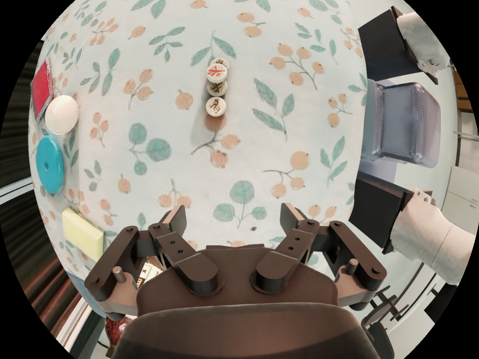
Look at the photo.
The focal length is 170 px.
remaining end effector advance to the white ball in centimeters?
1.5

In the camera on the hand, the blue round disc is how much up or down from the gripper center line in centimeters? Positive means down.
-6.1

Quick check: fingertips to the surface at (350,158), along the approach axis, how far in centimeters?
7.0

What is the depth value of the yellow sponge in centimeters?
19.7

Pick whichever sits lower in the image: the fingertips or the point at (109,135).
the fingertips

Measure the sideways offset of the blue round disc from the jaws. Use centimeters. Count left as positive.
34.6

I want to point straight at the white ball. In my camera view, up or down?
up

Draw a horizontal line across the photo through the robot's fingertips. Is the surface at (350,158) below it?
no

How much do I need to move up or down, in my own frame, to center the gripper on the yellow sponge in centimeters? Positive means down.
8.1

